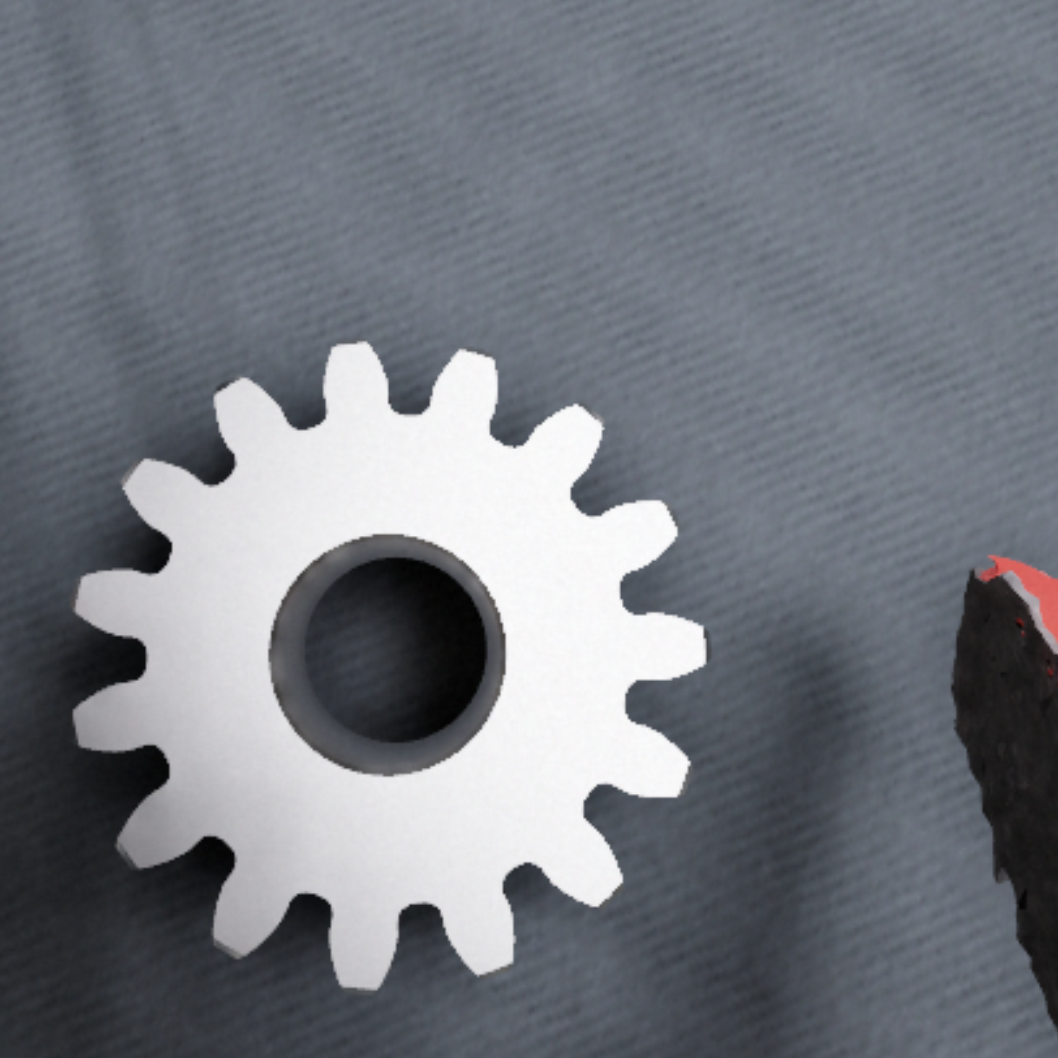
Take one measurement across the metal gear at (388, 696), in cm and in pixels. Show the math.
Real size ≈ 3.6 cm
Opposite edges: (383, 982), (395, 411)
Size in the image = √((395 - 383)² + (982 - 411)²) = 571 px
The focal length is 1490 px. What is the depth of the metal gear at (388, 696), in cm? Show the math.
Depth = focal length × real size / size in the image = 1490 × 3.6 / 571 = 9.4 cm
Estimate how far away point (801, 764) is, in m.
0.121
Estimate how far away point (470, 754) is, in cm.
9.6
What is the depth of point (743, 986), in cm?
11.8
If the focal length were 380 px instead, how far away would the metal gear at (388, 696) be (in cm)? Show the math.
Depth = focal length × real size / size in the image = 380 × 3.6 / 571 = 2.4 cm
